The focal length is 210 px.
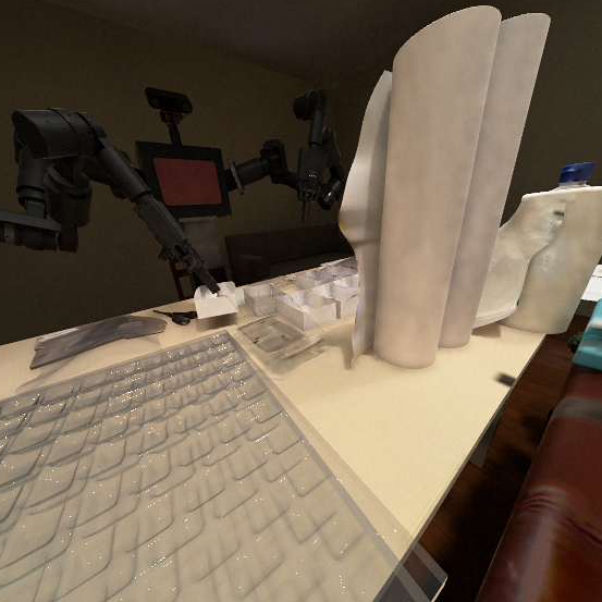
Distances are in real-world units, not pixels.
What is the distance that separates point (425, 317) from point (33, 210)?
87.6 centimetres

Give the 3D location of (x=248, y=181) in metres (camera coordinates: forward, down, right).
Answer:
(1.043, -0.579, -0.258)

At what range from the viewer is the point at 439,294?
0.889ft

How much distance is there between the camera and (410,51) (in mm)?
208

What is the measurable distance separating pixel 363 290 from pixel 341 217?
0.106 meters

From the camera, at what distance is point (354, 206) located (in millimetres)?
265

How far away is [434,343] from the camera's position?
0.299 m

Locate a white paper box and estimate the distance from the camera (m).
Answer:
(224,305), 0.445 m

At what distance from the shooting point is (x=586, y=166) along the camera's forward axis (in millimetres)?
373

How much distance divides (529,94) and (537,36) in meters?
0.044

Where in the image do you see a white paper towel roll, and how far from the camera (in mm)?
(553, 274), 343 mm

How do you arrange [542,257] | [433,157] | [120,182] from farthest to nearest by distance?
[120,182], [542,257], [433,157]

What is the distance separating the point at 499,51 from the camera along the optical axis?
23.2 centimetres

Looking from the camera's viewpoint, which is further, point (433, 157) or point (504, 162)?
point (504, 162)

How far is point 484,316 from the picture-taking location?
37.5 cm

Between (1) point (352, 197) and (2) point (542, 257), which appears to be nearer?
(1) point (352, 197)

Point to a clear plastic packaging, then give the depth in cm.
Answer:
[307,331], 35.9 cm

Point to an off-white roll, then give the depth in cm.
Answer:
(437, 101), 20.7 cm

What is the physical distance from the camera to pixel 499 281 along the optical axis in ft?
1.269

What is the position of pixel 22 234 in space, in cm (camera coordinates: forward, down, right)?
(46.3, -15.5, -65.3)

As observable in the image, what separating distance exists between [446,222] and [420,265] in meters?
0.048
